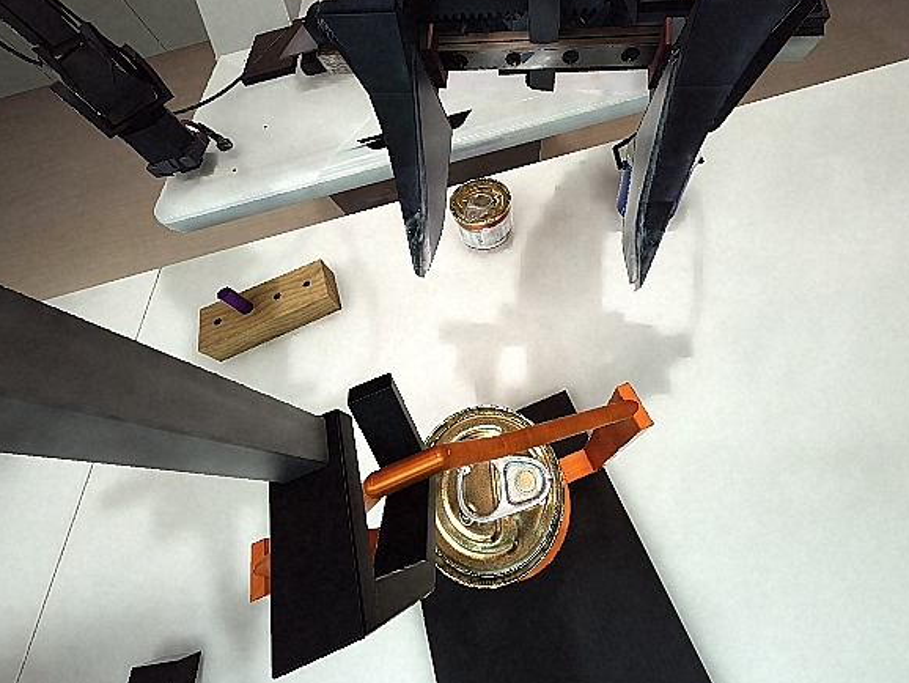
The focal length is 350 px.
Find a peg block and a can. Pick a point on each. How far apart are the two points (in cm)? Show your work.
Peg block: at (230, 329), depth ~ 29.2 cm
Can: at (511, 575), depth ~ 11.1 cm
Gap across the image ~ 22.7 cm
Depth gap = 29.2 - 11.1 = 18.1 cm
Straight-line distance = sqrt(gap across the image**2 + depth gap**2) = sqrt(22.7**2 + 18.1**2) = 29.0 cm
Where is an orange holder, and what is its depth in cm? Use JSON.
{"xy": [617, 435], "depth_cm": 11.4}
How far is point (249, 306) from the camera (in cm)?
29.5
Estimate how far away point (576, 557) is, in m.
0.194
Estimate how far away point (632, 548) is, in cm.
19.2
